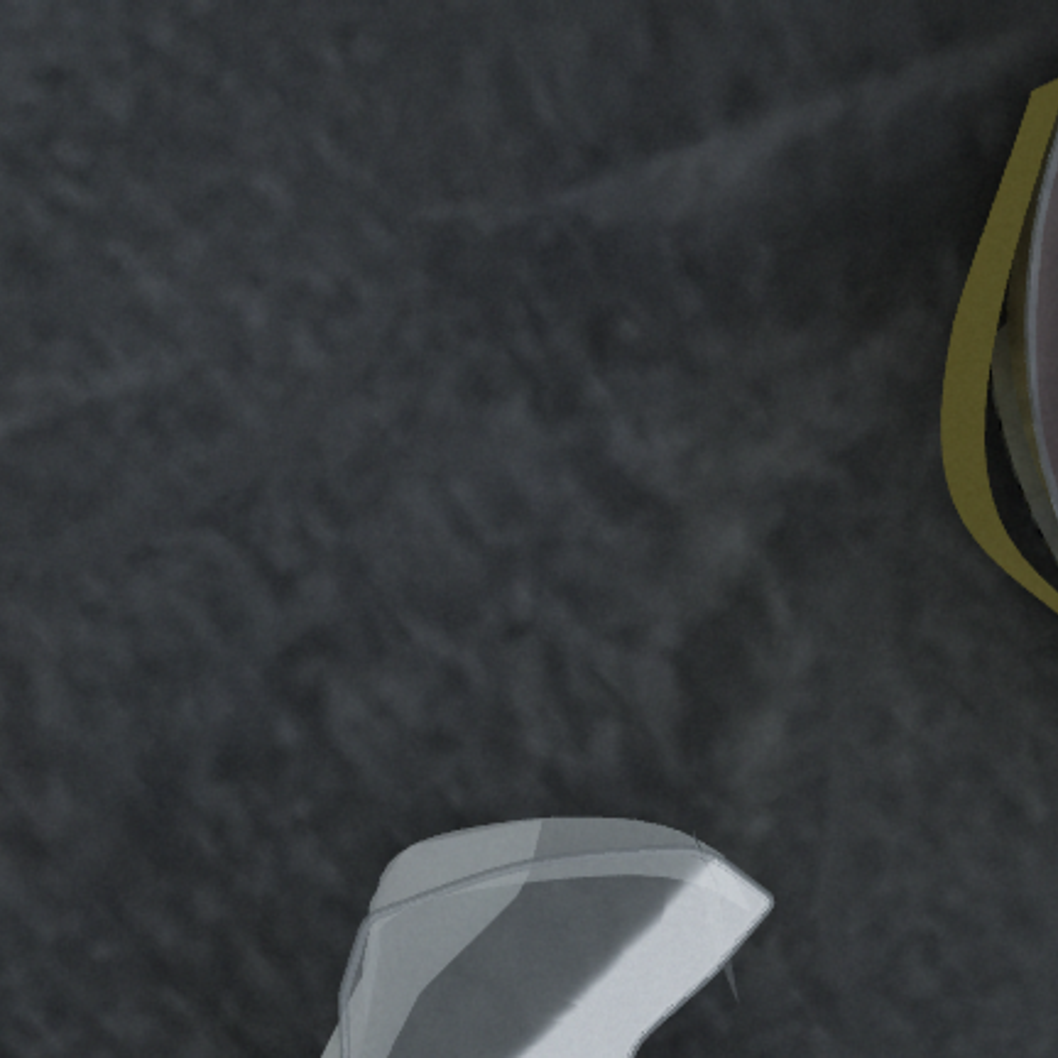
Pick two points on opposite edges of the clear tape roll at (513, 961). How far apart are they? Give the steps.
Actual size ≈ 3.3 cm
Edge pixels: (355, 937), (749, 937)
Apparent size = 749 − 355 = 394 px
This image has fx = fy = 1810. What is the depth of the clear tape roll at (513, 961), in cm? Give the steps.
Depth = focal length × actual size ÷ apparent size = 1810 × 3.3 ÷ 394 = 15.2 cm
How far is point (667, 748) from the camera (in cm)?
17.1
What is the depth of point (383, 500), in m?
0.174
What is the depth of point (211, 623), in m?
0.174
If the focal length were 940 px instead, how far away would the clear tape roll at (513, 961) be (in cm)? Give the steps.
Depth = focal length × actual size ÷ apparent size = 940 × 3.3 ÷ 394 = 7.9 cm
